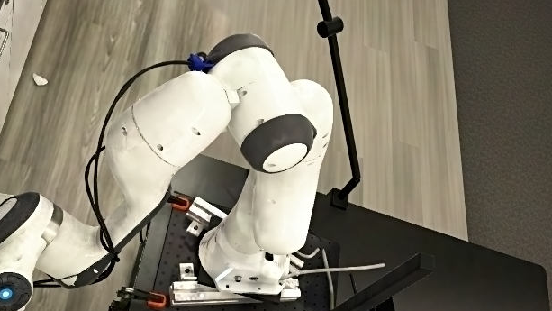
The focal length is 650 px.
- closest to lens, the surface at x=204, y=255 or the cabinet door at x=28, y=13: the surface at x=204, y=255
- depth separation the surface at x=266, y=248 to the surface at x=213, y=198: 0.47 meters
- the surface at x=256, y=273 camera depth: 1.43 meters
